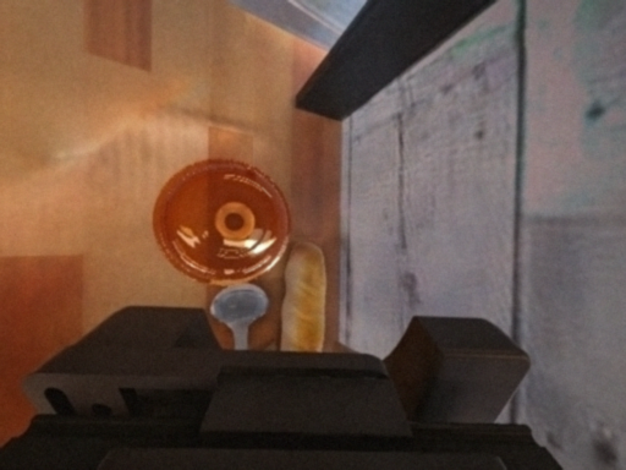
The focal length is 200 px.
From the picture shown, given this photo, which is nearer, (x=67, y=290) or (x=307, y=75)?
(x=67, y=290)

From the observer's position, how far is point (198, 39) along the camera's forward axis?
131mm

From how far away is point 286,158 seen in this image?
160 millimetres

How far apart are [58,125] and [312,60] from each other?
172mm

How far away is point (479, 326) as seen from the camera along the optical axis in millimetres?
46

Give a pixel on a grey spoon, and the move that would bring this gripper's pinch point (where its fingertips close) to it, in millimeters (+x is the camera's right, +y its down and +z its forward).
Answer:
[246,299], offset (-42, -34, -1)

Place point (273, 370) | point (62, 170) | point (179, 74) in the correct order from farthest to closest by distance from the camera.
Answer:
point (179, 74) > point (62, 170) > point (273, 370)

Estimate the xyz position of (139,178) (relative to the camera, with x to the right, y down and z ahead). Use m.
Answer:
(-0.103, -0.034, 0.119)

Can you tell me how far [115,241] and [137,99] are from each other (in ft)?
0.28

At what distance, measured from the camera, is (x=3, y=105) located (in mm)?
96

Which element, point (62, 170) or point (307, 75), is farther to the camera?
point (307, 75)

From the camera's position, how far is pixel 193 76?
0.13 meters

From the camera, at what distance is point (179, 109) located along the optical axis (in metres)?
0.13

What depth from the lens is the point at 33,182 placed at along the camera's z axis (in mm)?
100

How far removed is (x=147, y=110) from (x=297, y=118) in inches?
3.92

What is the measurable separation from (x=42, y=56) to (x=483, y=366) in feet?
0.71

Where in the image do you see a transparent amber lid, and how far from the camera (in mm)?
[197, 230], 120 mm

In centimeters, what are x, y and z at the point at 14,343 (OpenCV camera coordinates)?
(-14.7, 5.3, 9.8)

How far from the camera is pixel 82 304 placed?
0.11 meters
